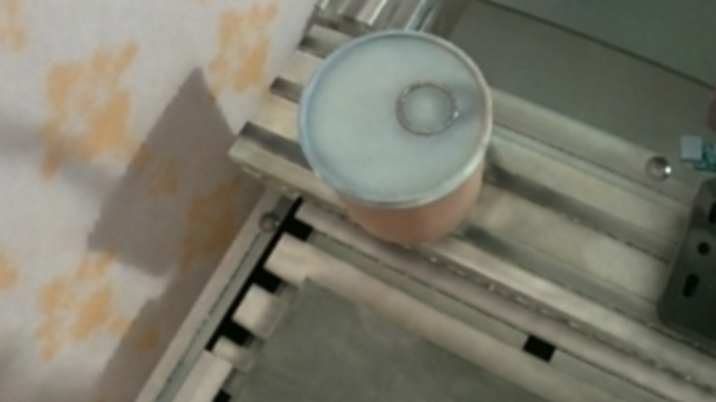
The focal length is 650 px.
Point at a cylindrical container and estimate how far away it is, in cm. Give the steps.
Pixel: (407, 87)
Opposite edges: (336, 49), (471, 209)
Apparent size = sqrt((471 - 336)^2 + (209 - 49)^2) = 209 px
True size ≈ 8.6 cm
Distance from the camera = focal length * true size / apparent size = 650 * 8.6 / 209 = 26.7 cm
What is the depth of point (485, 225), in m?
0.284
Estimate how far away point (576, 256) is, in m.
0.267
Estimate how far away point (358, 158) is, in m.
0.238
